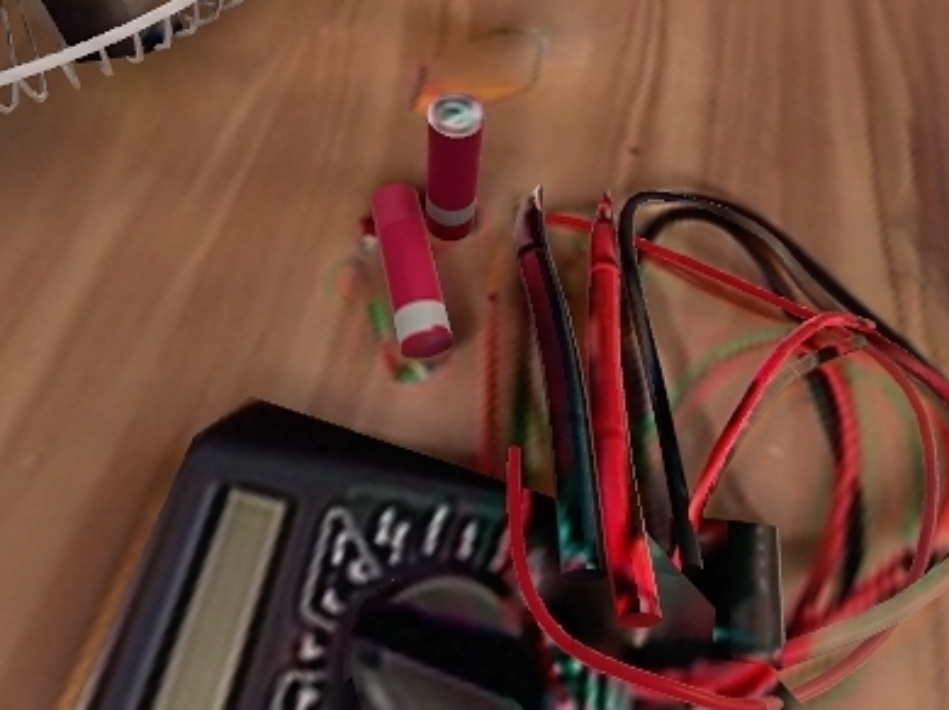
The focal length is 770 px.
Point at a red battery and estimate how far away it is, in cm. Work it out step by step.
Position in the image: (400, 244)
Edges: (394, 185), (428, 357)
Span in the image = sqrt((428 - 394)**2 + (357 - 185)**2) = 175 px
Real span ~ 5.0 cm
Depth = focal length * real span / span in the image = 770 * 5.0 / 175 = 22.0 cm
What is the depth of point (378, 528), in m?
0.17
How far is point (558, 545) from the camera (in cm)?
16.2
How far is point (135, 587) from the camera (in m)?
0.16
